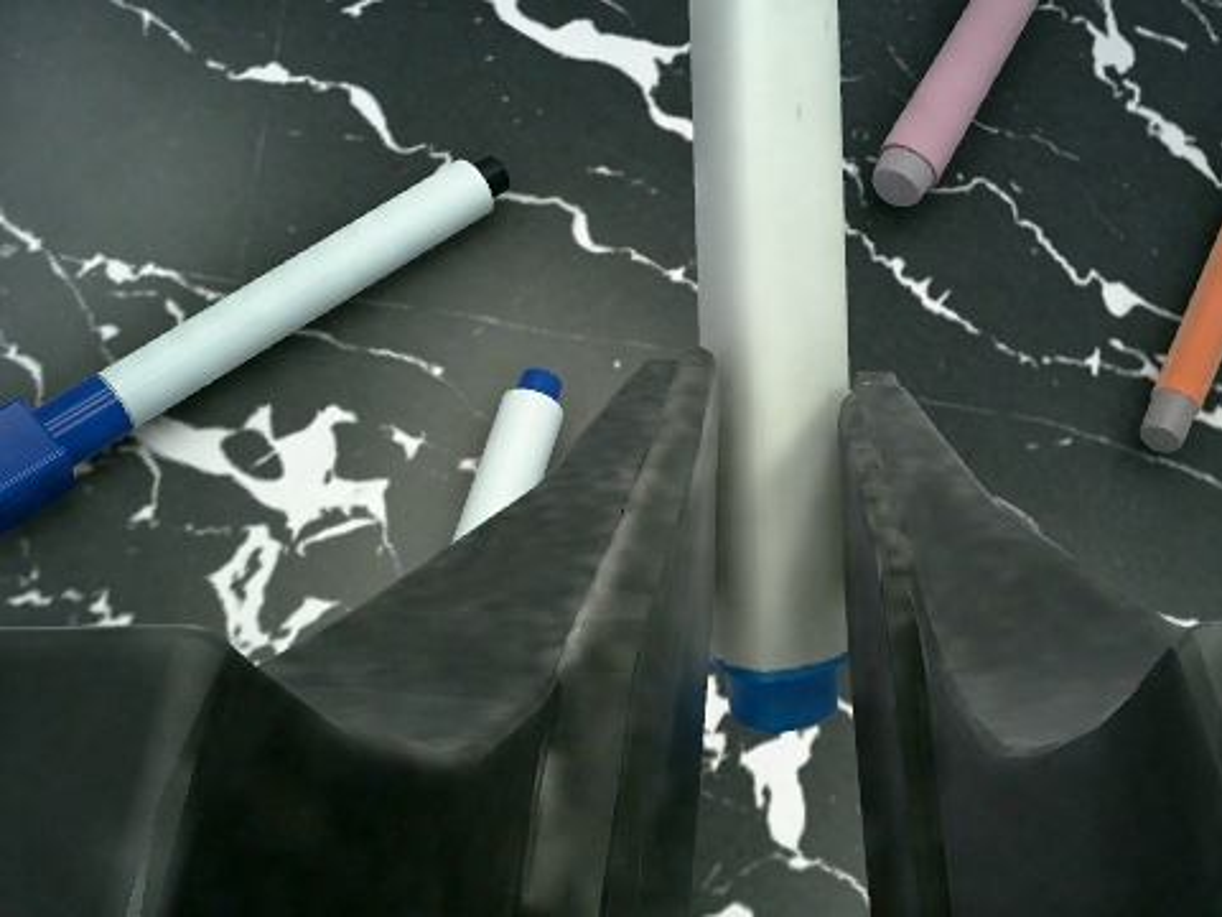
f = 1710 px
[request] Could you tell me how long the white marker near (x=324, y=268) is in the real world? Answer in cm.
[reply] ~7.1 cm.
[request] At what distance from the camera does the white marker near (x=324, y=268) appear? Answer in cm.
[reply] ~26.2 cm.
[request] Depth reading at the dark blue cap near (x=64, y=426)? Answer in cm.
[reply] ~24.0 cm.
